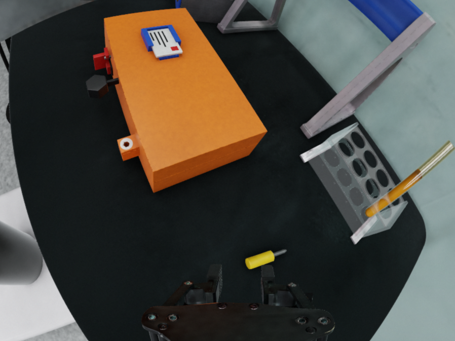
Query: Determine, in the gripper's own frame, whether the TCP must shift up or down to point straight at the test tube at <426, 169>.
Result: For pointing at the test tube at <426, 169>, the required vertical shift in the gripper's own frame is up.
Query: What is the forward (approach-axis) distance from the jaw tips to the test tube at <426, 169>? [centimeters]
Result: 12.0 centimeters forward.
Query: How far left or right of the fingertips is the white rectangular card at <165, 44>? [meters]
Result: 0.109 meters to the left to line up with the white rectangular card at <165, 44>.
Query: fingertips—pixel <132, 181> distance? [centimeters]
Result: Looks like 18.7 centimeters.
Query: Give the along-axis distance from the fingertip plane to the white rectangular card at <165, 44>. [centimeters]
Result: 14.3 centimeters in the pointing direction.
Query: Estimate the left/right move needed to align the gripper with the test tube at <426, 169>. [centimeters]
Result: I'd say 25.3 centimeters to the right.
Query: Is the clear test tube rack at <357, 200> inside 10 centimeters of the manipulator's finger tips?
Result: no
